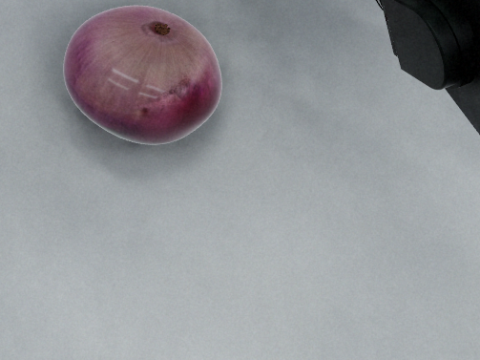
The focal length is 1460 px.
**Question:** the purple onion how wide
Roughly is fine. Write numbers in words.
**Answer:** Eight centimetres

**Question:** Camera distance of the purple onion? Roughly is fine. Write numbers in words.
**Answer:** Seventy-three centimetres

